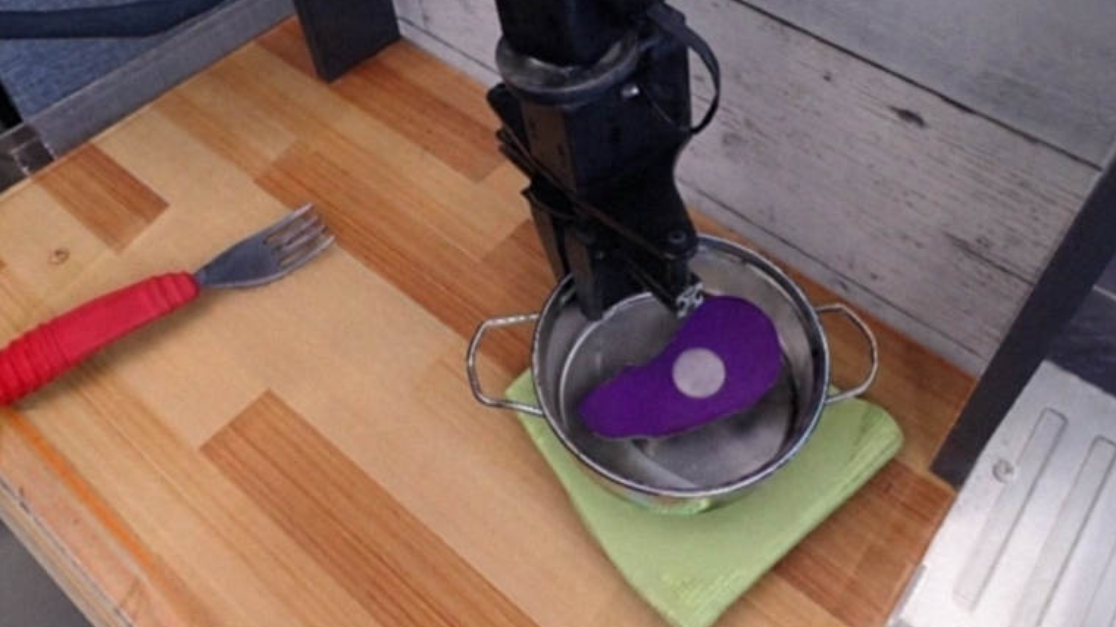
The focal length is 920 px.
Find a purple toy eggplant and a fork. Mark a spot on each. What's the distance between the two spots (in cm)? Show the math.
Purple toy eggplant: at (702, 377), depth ≈ 29.7 cm
Fork: at (44, 351), depth ≈ 32.7 cm
Gap across the image ≈ 23.3 cm
Depth gap = 32.7 − 29.7 = 3.0 cm
Distance = √(gap across the image² + depth gap²) = √(23.3² + 3.0²) = 23.5 cm
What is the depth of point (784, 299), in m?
0.310
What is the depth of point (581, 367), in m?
0.319
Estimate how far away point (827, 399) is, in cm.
28.5
